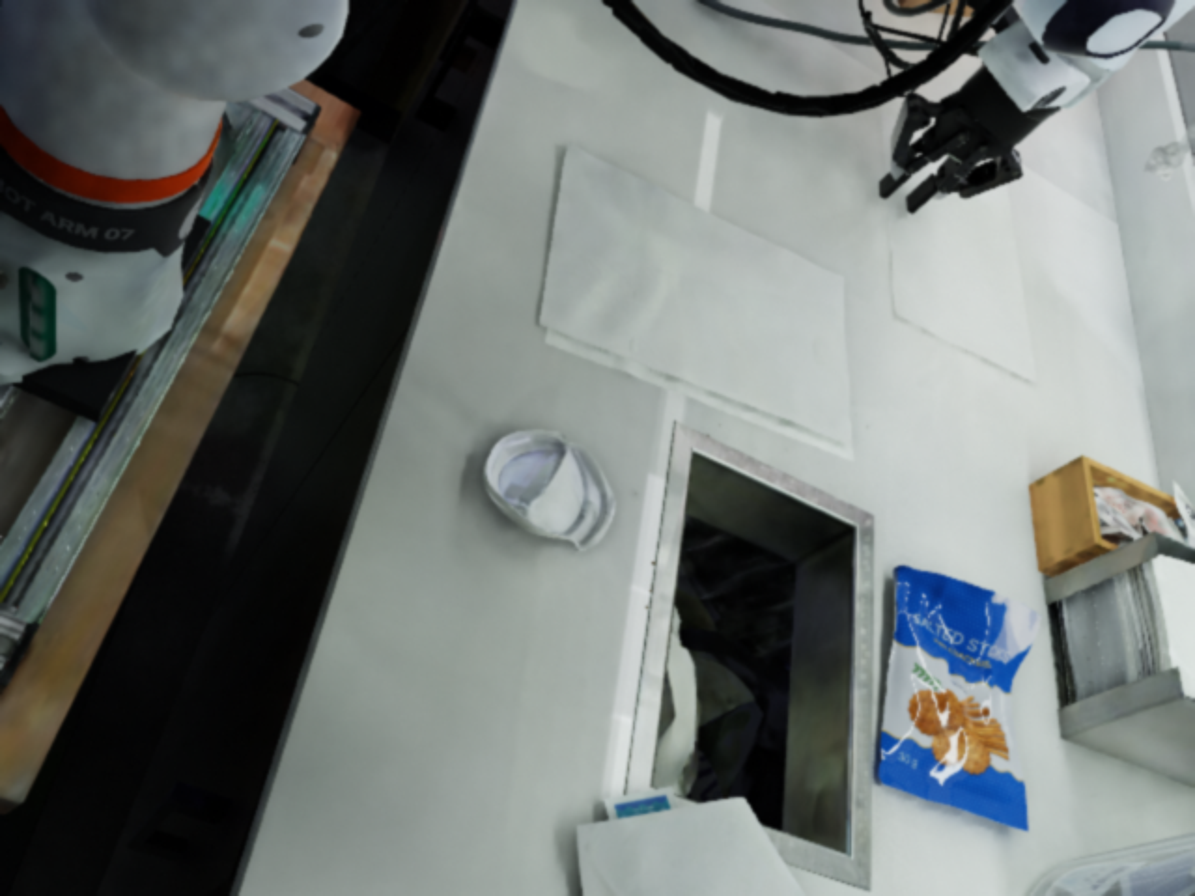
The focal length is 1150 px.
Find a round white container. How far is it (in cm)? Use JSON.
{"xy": [559, 484], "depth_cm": 74.7}
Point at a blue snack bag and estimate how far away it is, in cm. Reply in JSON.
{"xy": [953, 630], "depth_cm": 86.0}
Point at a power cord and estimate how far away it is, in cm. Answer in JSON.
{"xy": [844, 36], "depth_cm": 114.1}
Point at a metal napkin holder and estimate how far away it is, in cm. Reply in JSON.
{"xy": [1138, 723], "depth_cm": 85.7}
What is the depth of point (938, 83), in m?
1.29
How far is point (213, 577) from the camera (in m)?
1.51
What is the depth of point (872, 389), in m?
0.98
